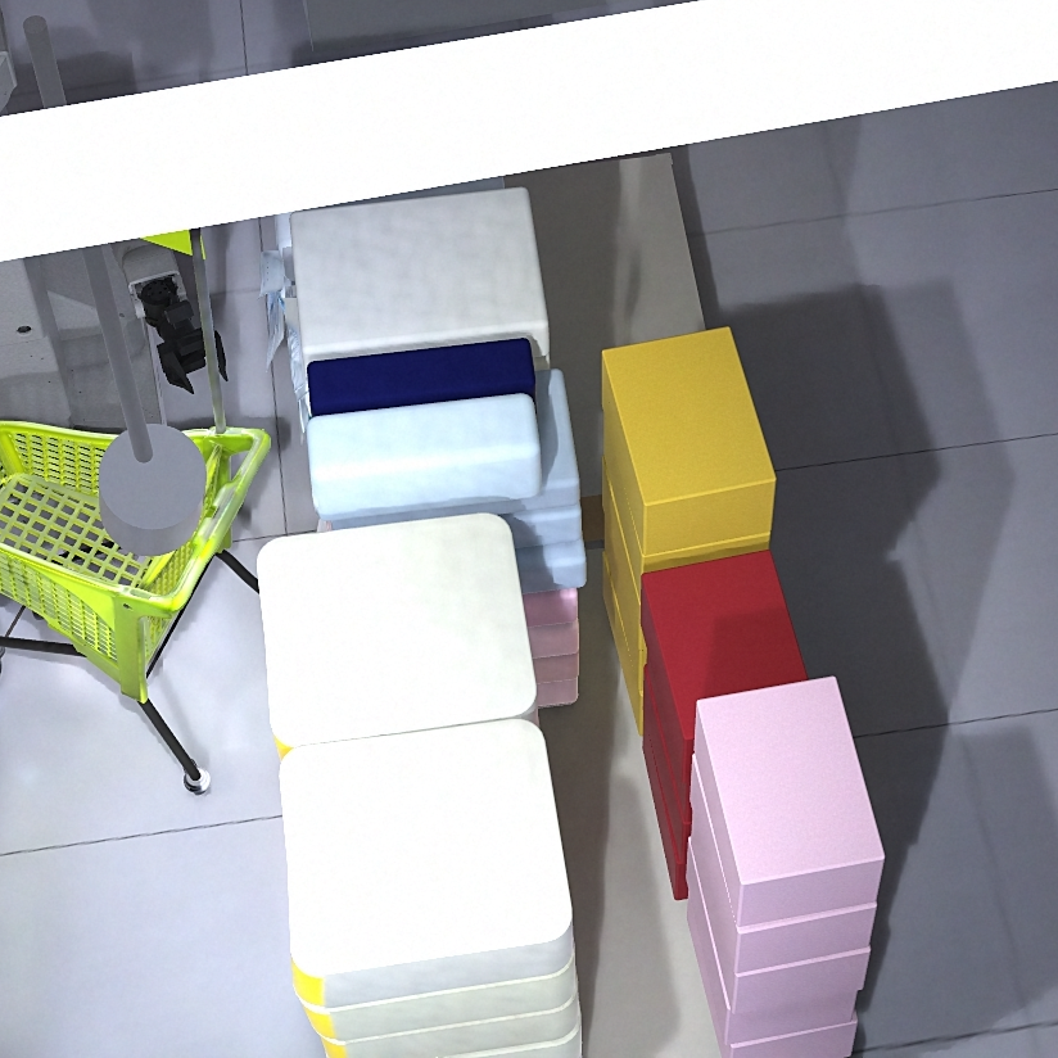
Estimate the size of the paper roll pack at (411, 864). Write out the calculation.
True size: about 40.0 cm
Edge pixels: (287, 880), (562, 845)
Apparent size = sqrt((562 - 287)^2 + (880 - 845)^2) = 277 px
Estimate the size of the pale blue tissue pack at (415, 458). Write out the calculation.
True size: about 35.9 cm
Edge pixels: (309, 470), (540, 444)
Apparent size = sqrt((540 - 309)^2 + (470 - 444)^2) = 232 px
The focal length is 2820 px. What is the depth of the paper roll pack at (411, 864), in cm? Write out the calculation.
Depth = focal length * true size / apparent size = 2820 * 40.0 / 277 = 407.2 cm
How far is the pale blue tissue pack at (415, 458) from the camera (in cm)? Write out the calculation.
Depth = focal length * true size / apparent size = 2820 * 35.9 / 232 = 436.4 cm
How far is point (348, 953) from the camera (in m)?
4.00
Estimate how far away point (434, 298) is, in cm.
456.8
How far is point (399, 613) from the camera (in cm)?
430.7
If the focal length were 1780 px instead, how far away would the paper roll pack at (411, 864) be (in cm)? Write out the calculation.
Depth = focal length * true size / apparent size = 1780 * 40.0 / 277 = 257.0 cm
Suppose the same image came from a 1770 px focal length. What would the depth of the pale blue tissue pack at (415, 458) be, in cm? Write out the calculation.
Depth = focal length * true size / apparent size = 1770 * 35.9 / 232 = 273.9 cm
